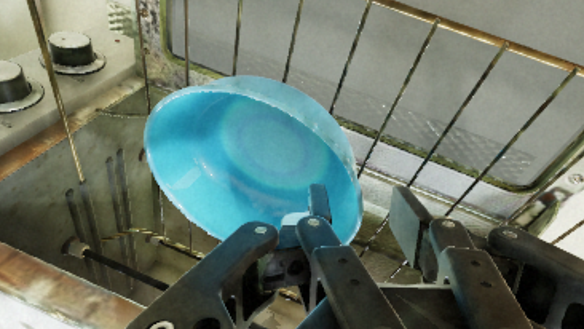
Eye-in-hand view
Prompt: Give the depth of the spot at pixel (181, 259) relative to the camera.
a) 84.4 cm
b) 45.9 cm
Response: b)

Prompt: Could you estimate how far the spot at pixel (332, 182) is from the camera?
a) 34.7 cm
b) 11.8 cm
c) 59.5 cm
d) 20.2 cm
Response: d)

Prompt: What's the depth to the spot at pixel (98, 307)?
a) 5.6 cm
b) 9.5 cm
c) 3.4 cm
d) 16.0 cm
Response: d)

Prompt: Which has the lower depth value, the spot at pixel (139, 317) or the spot at pixel (267, 198)?
a) the spot at pixel (139, 317)
b) the spot at pixel (267, 198)
Response: a)

Prompt: Straight-line distance, the spot at pixel (149, 55) to the spot at pixel (98, 307)?
a) 19.9 cm
b) 40.0 cm
Response: a)

Prompt: What distance is the spot at pixel (149, 55) from the camera at?
a) 28.4 cm
b) 16.3 cm
c) 5.4 cm
d) 9.3 cm
Response: a)

Prompt: Find the depth of the spot at pixel (329, 152).
a) 19.1 cm
b) 41.5 cm
Response: a)

Prompt: Distance between the spot at pixel (332, 182) and the spot at pixel (181, 259) please
a) 61.1 cm
b) 113.9 cm
c) 32.7 cm
d) 212.6 cm
Response: c)

